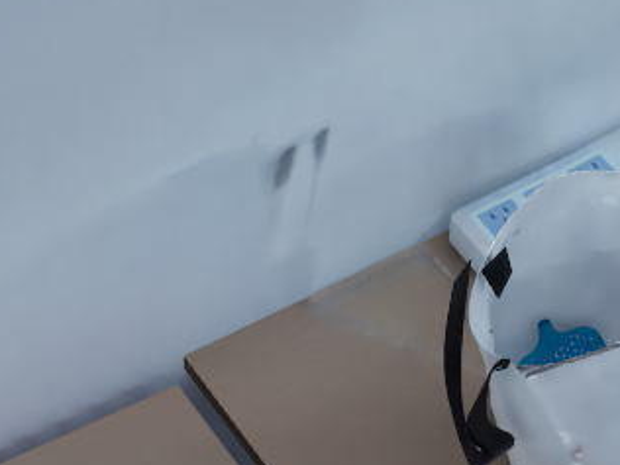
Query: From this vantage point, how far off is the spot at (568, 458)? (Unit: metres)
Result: 2.41
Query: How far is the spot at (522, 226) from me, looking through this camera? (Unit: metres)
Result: 2.48
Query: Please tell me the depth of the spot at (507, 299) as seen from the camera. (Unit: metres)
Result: 2.55
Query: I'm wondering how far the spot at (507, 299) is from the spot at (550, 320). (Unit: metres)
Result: 0.05
